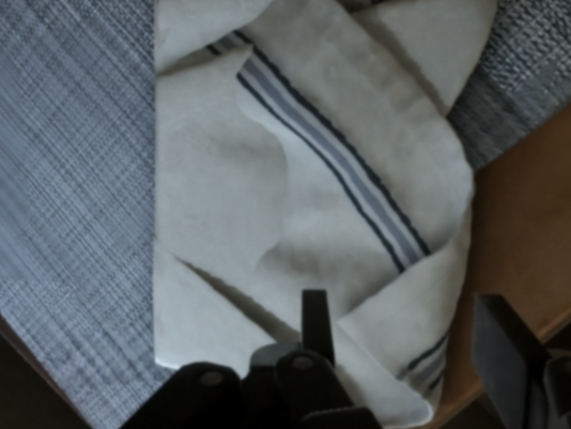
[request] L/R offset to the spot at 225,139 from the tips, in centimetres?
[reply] 6.2cm left
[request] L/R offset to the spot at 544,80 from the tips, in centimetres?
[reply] 6.2cm right
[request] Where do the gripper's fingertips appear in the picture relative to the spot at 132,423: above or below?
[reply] above
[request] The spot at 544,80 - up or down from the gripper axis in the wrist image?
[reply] up
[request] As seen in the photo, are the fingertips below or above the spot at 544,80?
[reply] below
